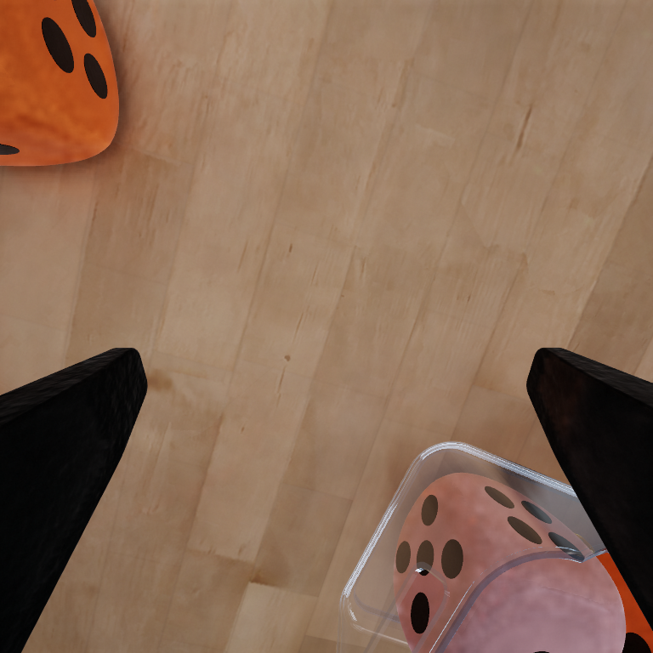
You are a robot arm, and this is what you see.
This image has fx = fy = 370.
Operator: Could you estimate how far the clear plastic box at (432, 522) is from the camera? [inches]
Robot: 6.6 inches
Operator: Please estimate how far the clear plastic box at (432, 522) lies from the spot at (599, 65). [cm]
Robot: 24.6 centimeters
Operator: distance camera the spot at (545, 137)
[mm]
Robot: 197 millimeters
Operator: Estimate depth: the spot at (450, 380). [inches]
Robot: 8.8 inches
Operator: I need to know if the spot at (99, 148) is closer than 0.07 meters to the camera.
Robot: no
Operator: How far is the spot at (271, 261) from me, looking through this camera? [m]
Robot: 0.205 meters
